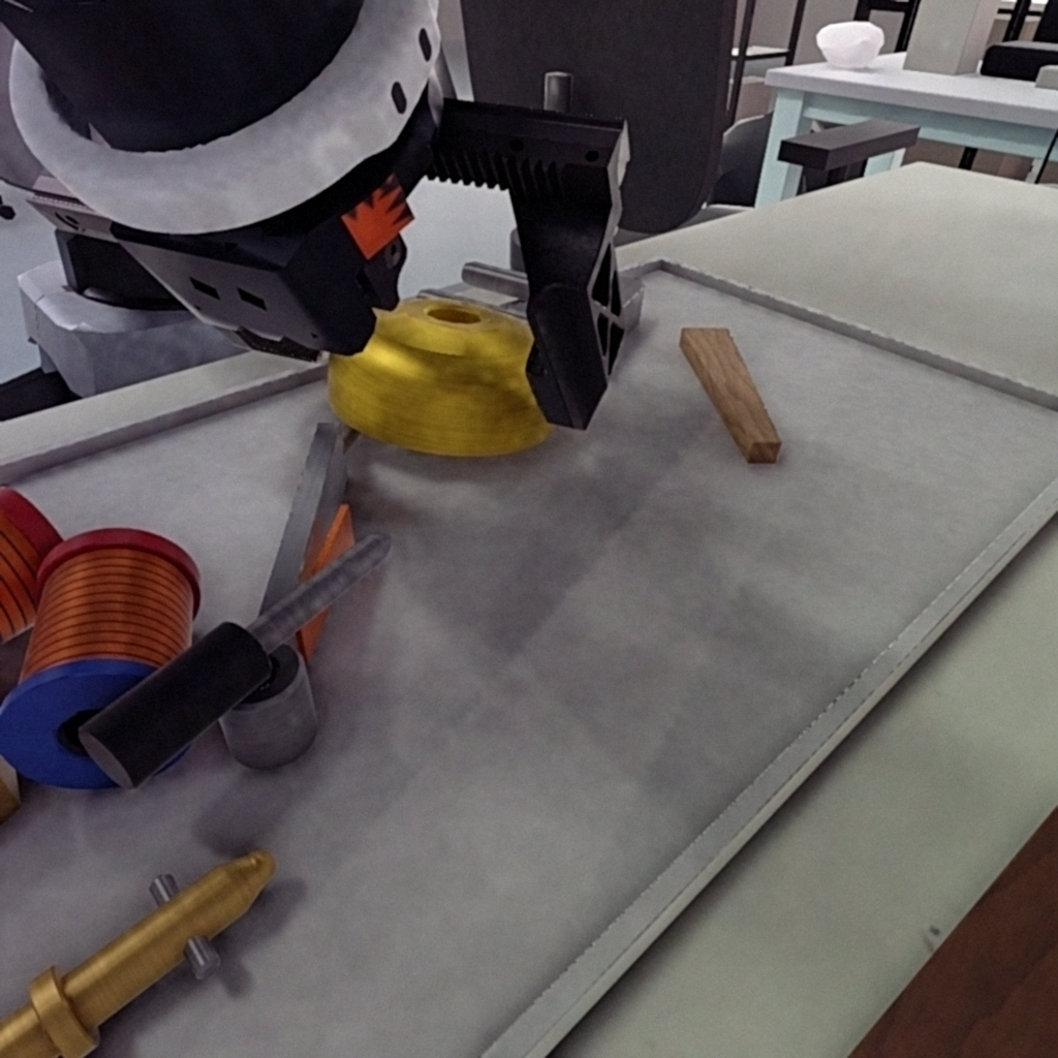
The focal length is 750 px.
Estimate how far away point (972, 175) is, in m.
0.540
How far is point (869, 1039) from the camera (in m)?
0.094
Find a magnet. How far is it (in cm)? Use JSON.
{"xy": [501, 277], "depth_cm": 29.6}
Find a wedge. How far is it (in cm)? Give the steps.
Pixel: (725, 384)
Opposite edges: (713, 404), (753, 381)
Apparent span = sqrt((753 - 713)^2 + (404 - 381)^2) = 46 px
Actual span: about 1.5 cm
Depth = focal length * actual span / apparent span = 750 * 1.5 / 46 = 24.5 cm
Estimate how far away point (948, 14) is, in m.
1.324
